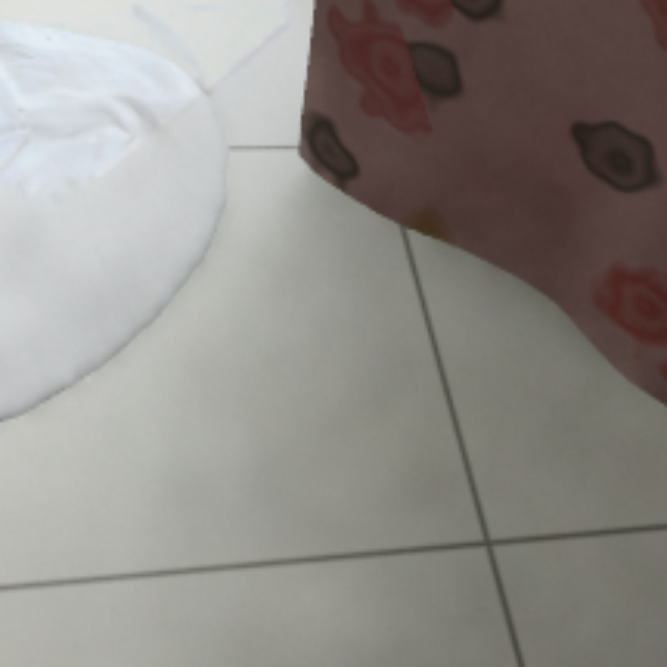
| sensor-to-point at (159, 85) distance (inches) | 56.3 |
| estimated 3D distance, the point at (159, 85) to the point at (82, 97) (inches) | 3.3 |
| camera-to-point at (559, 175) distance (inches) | 16.6 |
